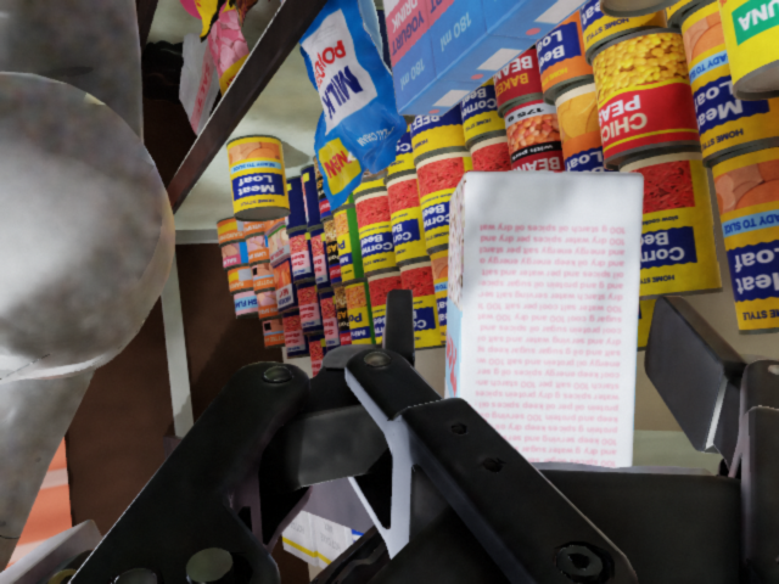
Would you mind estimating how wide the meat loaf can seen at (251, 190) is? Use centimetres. 6.4 cm wide.
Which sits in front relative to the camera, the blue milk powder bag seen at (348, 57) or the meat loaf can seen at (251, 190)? The blue milk powder bag is closer to the camera.
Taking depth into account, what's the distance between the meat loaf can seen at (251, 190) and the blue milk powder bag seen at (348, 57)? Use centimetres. I'd say 32.5 cm.
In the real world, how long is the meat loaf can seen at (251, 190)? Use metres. My estimate is 0.107 m.
